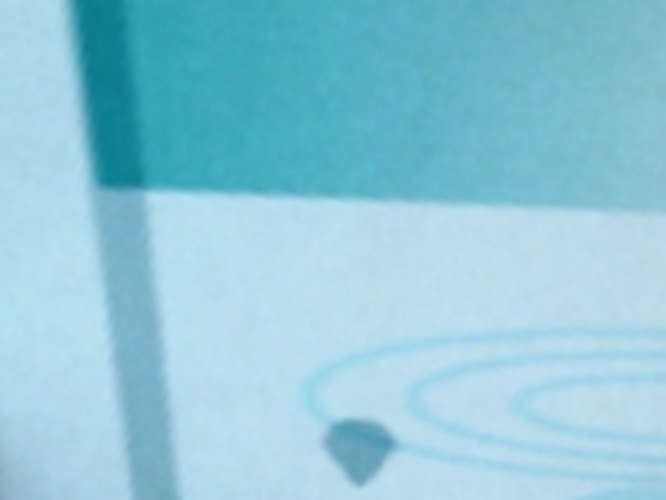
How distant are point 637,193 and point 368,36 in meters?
0.01

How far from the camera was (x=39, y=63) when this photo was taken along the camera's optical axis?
0.08 meters

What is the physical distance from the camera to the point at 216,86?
0.252 feet

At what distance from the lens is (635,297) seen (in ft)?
0.28

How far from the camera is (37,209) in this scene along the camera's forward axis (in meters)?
0.08

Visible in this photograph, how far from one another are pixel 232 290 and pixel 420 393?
0.01m

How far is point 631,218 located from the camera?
3.20 inches

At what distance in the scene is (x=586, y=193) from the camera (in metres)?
0.08

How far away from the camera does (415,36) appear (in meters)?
0.07

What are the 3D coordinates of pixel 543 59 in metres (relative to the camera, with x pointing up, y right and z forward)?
(0.008, 0.008, 0.076)

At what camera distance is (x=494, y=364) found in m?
0.09

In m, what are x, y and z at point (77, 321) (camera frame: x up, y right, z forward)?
(-0.003, -0.012, 0.086)

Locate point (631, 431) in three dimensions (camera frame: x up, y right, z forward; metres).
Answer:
(-0.009, 0.014, 0.091)

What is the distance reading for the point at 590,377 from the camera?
0.09 m
